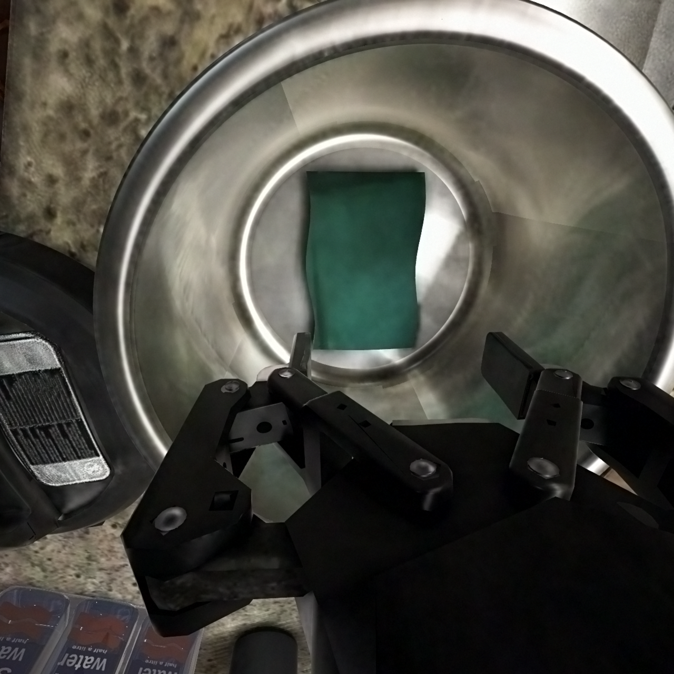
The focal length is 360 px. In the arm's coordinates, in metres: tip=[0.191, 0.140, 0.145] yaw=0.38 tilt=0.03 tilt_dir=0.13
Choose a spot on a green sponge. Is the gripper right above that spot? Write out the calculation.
Green sponge: at (359, 297)
Going straight down, the gripper lands at: (371, 298)
Gap right in the picture: about -0.008 m
Gap up in the picture: about 0.001 m
Picture right, in the arm's axes = (cos(yaw), sin(yaw)) = (cos(0.38), sin(0.38)) = (0.929, 0.371)
Picture up, in the arm's axes = (-sin(yaw), cos(yaw)) = (-0.371, 0.929)
Move = gap right * picture right + gap up * picture up = -0.008 * (0.929, 0.371) + 0.001 * (-0.371, 0.929) = (-0.008, -0.002) m
Goal = tip + move = (0.191, 0.140) + (-0.008, -0.002) = (0.183, 0.138) m
Length of the move = sqrt((-0.008)^2 + (-0.002)^2) = 0.008 m
Lined up (within 0.02 m)? 0.008 < 0.02, so yes
